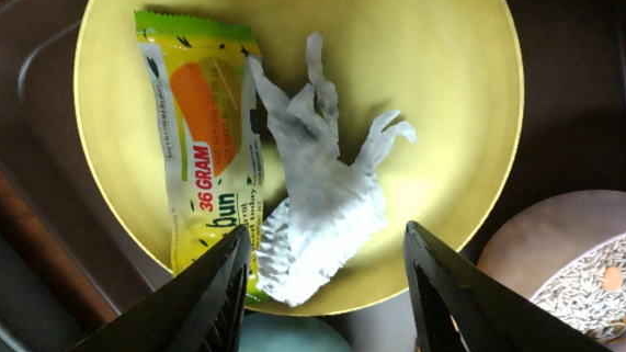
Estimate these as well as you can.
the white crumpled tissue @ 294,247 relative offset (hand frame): Left: 1.2 cm / down: 1.5 cm / forward: 0.8 cm.
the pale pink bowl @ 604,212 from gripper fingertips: 11.0 cm.
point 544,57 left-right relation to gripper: Right.
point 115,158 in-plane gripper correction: Left: 9.9 cm / up: 1.3 cm.
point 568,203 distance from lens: 11.8 cm.
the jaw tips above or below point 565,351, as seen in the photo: Above.
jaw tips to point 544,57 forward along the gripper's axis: 5.8 cm.
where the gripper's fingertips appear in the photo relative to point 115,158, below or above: Below.
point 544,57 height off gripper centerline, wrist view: Up: 5.5 cm.
